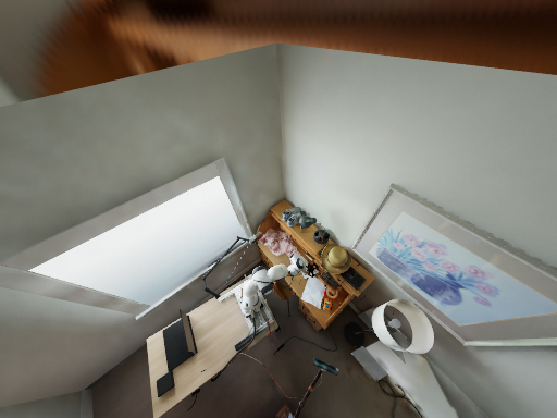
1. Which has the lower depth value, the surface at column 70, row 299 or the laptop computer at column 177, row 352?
surface at column 70, row 299
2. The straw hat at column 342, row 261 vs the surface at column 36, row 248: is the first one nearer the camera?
no
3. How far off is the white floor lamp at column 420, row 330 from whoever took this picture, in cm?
130
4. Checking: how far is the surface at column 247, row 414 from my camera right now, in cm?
184
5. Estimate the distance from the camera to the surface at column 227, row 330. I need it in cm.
171
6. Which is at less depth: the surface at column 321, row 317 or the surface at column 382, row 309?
surface at column 382, row 309
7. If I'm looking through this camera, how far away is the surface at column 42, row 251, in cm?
97
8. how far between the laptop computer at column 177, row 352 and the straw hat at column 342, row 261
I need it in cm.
174
